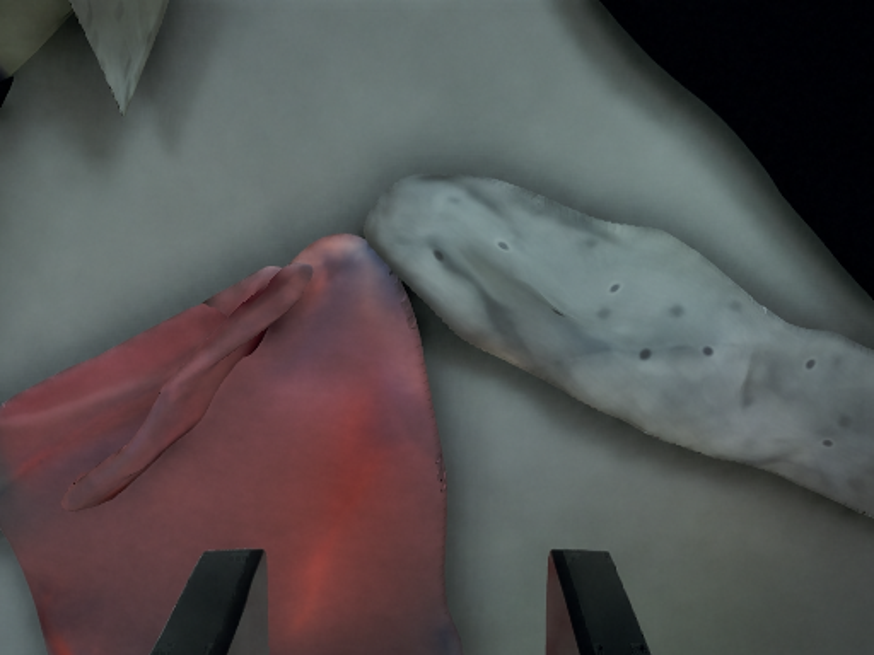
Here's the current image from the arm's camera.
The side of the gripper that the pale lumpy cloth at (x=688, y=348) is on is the right.
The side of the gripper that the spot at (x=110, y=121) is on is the left.
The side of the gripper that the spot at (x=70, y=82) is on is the left.
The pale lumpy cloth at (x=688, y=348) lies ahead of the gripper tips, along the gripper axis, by 54 millimetres.
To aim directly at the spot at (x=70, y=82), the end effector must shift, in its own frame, up.
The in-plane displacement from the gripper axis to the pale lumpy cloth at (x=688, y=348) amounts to 45 millimetres right and 19 millimetres up.
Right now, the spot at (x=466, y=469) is 66 millimetres from the gripper tips.
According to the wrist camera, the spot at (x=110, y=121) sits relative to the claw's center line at 55 millimetres up.
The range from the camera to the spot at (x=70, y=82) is 164 millimetres.
